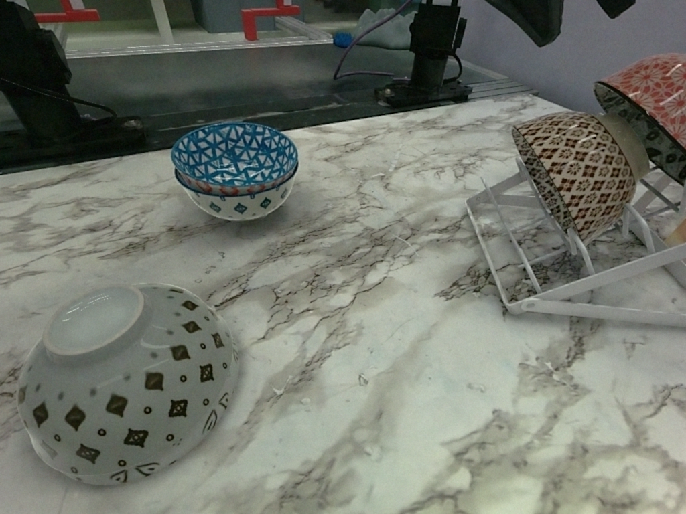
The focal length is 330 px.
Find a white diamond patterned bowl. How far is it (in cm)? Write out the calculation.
Location: (127, 347)
Opposite edges: (83, 292), (162, 450)
Size in the image = sqrt((162 - 83)^2 + (450 - 292)^2) = 177 px
Physical size: about 9.9 cm
Distance from the camera = focal length * physical size / size in the image = 330 * 9.9 / 177 = 18.5 cm
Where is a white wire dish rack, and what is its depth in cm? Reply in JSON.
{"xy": [610, 276], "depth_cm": 24.4}
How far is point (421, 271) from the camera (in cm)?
31.5
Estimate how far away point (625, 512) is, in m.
0.18
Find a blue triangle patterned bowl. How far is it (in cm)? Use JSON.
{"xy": [231, 150], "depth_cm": 37.0}
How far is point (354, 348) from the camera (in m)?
0.25
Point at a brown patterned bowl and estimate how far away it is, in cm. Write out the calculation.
Location: (591, 193)
Opposite edges: (557, 112), (620, 217)
Size in the image = sqrt((620 - 557)^2 + (217 - 112)^2) = 122 px
Physical size: about 9.0 cm
Distance from the camera = focal length * physical size / size in the image = 330 * 9.0 / 122 = 24.3 cm
